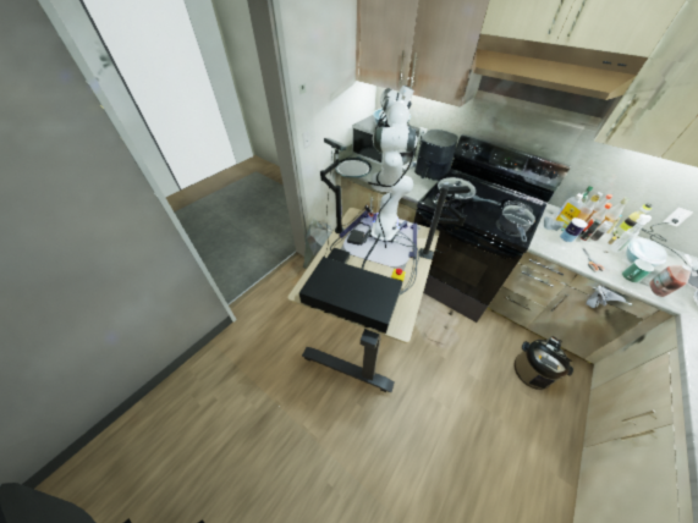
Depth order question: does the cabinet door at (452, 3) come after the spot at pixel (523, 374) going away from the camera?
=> no
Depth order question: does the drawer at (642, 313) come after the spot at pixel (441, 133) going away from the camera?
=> no
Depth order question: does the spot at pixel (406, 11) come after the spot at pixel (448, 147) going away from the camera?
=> no
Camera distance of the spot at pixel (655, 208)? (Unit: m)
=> 1.63 metres
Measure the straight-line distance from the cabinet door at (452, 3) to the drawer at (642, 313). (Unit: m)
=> 2.07 metres
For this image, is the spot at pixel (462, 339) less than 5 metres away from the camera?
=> yes
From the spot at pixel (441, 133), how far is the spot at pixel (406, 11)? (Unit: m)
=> 0.82 metres
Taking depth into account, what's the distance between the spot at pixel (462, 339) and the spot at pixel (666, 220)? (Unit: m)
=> 1.51 metres
